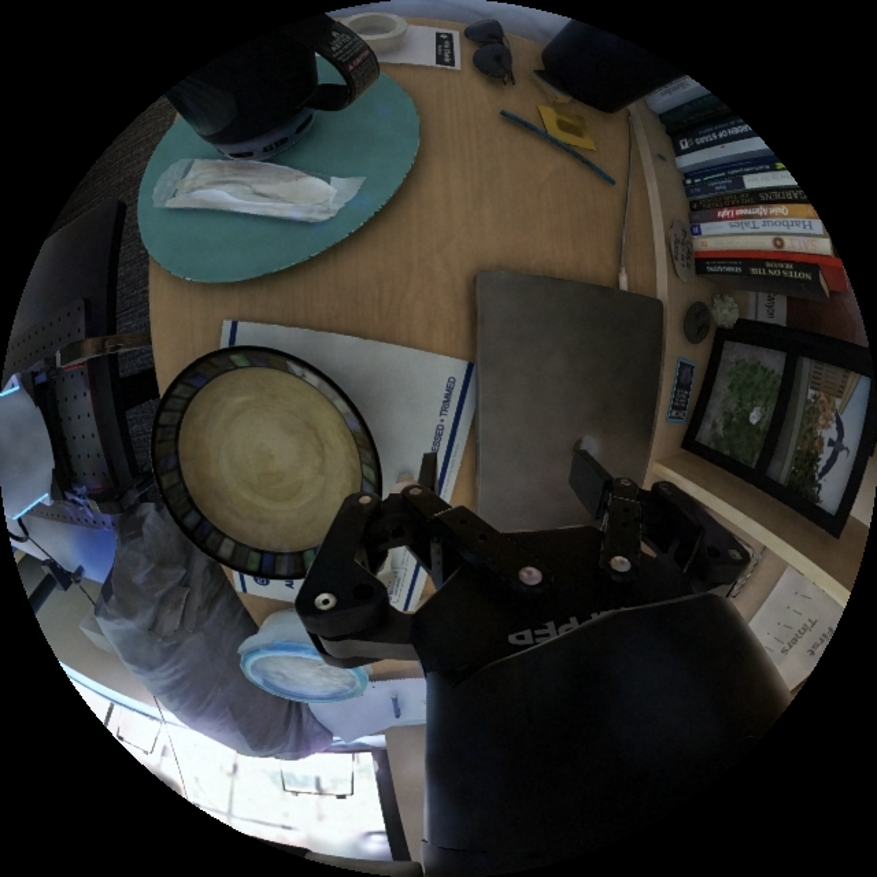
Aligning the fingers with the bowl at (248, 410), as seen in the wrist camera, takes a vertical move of 0.014 metres up.
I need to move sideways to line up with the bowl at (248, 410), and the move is 0.199 metres left.
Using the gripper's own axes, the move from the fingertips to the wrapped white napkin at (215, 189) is 0.224 metres left, 0.216 metres up and 0.057 metres forward.
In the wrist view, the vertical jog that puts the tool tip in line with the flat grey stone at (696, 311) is 0.130 metres up.
